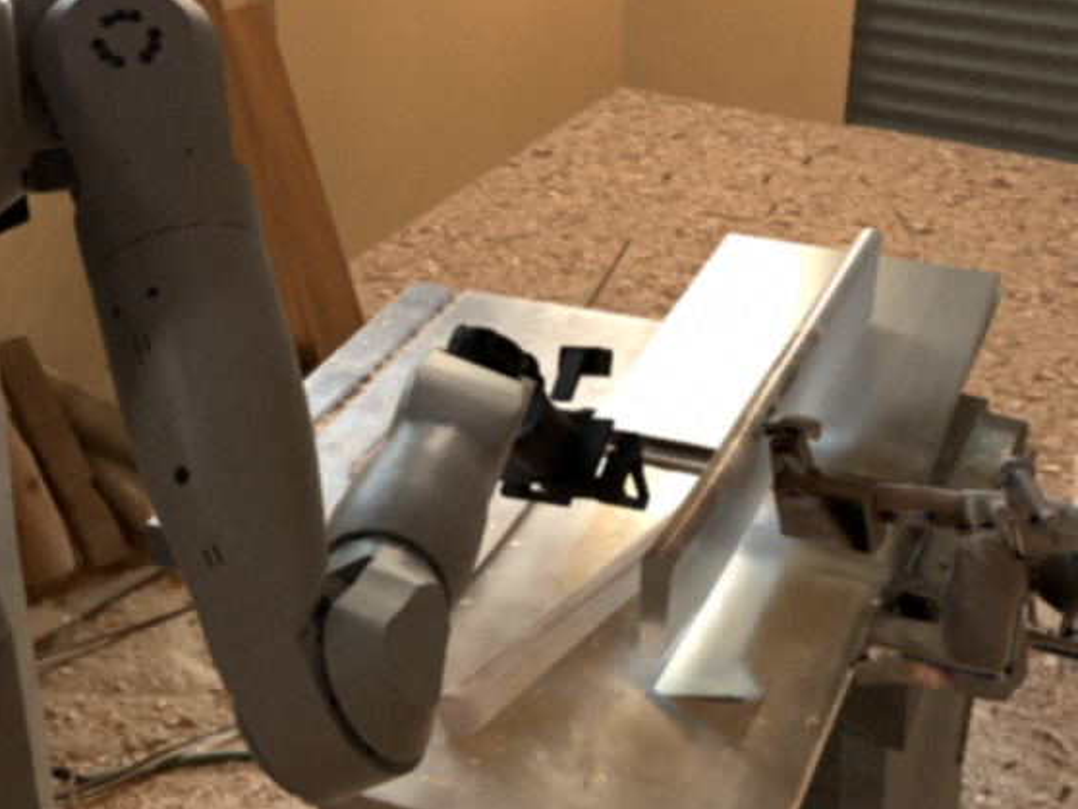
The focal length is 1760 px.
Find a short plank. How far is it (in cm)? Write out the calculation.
Position in the image: (97, 541)
Opposite edges: (3, 341), (112, 565)
Apparent span = √((112 − 3)² + (565 − 341)²) = 249 px
Real span ≈ 49.7 cm
Distance from the camera = focal length × real span ÷ apparent span = 1760 × 49.7 ÷ 249 = 351.3 cm
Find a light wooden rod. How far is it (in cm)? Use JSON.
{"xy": [468, 707], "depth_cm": 143.4}
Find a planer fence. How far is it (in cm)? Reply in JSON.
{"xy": [740, 464], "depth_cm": 159.8}
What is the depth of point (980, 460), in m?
1.848
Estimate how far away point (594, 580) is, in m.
1.597
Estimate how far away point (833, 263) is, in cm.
231.2
